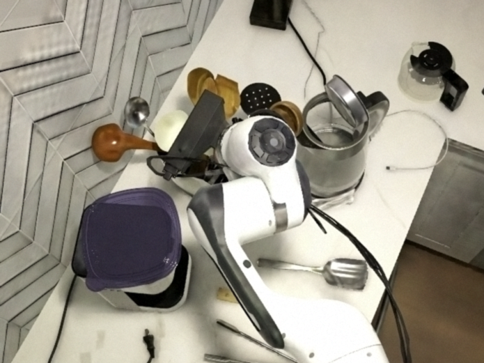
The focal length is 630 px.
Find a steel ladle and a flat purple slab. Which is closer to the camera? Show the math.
Steel ladle: pixel (132, 106), depth ≈ 126.5 cm
Flat purple slab: pixel (161, 242), depth ≈ 110.1 cm
Depths: 110.1 < 126.5
Closer: flat purple slab
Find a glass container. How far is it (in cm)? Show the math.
Location: (419, 66)
Edge pixels: (400, 64), (468, 85)
Span in the image = √((468 - 400)² + (85 - 64)²) = 71 px
Actual span ≈ 15.9 cm
Distance = focal length · actual span / span in the image = 630 · 15.9 / 71 = 141.1 cm
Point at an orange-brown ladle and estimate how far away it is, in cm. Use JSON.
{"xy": [109, 150], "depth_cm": 123.0}
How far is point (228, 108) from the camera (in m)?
1.241
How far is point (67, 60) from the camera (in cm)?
105.7
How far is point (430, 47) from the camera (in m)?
1.422
